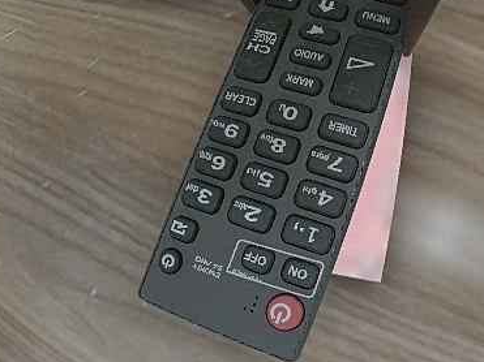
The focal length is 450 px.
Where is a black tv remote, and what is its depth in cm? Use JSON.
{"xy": [256, 212], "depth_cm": 10.3}
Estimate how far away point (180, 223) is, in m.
0.106
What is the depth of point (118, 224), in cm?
16.9
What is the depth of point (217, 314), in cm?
9.9
